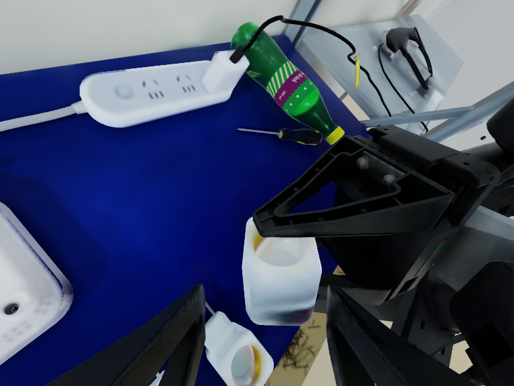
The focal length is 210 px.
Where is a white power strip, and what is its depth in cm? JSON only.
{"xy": [108, 90], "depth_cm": 21.9}
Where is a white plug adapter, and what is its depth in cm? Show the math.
Position in the image: (256, 367)
Edges: (210, 362), (250, 331)
Apparent size = sqrt((250 - 210)^2 + (362 - 331)^2) = 51 px
Physical size ≈ 4.0 cm
Distance = focal length * physical size / apparent size = 210 * 4.0 / 51 = 16.5 cm
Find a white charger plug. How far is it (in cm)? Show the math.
Position in the image: (220, 80)
Edges: (210, 63), (238, 81)
Apparent size = sqrt((238 - 210)^2 + (81 - 63)^2) = 33 px
Physical size ≈ 4.3 cm
Distance = focal length * physical size / apparent size = 210 * 4.3 / 33 = 27.4 cm
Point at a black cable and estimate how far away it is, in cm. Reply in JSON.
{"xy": [234, 58], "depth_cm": 24.3}
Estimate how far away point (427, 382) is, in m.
0.04
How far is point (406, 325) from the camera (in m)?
0.28
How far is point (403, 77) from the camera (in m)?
0.71
